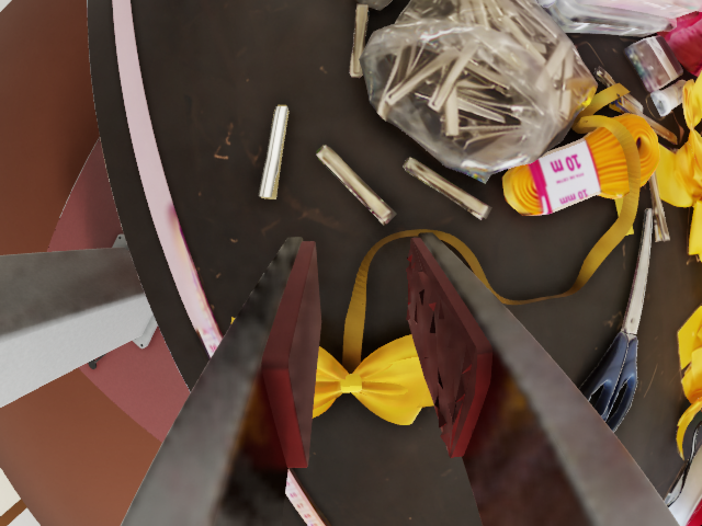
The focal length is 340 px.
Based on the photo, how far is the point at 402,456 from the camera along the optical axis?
16.1 cm

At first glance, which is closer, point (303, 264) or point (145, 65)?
point (303, 264)

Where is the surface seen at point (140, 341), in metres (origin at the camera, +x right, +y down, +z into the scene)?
(-0.436, 0.163, 0.592)

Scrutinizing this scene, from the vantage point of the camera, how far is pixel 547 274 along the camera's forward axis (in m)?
0.154

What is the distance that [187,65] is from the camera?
0.472 ft

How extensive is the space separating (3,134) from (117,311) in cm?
141.4

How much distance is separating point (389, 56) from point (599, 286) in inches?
6.54

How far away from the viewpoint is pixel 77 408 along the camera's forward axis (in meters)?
0.932

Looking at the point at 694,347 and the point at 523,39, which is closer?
the point at 523,39

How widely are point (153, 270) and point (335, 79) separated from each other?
13.2 cm

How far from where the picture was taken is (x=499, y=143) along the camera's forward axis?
0.451 ft

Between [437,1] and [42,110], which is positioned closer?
[437,1]

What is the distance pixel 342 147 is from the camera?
0.488 ft

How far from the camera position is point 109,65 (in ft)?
0.466

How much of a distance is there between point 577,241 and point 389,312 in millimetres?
110

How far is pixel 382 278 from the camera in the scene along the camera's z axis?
0.503 ft

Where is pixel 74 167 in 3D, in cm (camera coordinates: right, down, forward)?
(-97.4, -33.8, 86.7)

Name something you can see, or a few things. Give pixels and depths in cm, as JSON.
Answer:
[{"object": "short shiny bar", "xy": [275, 152], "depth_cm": 14.4}, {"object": "blue handled scissors", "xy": [611, 374], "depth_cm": 15.0}, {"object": "thin yellow ribbon", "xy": [354, 336], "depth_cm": 15.1}, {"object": "pink measuring tape", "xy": [158, 189], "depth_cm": 14.8}]
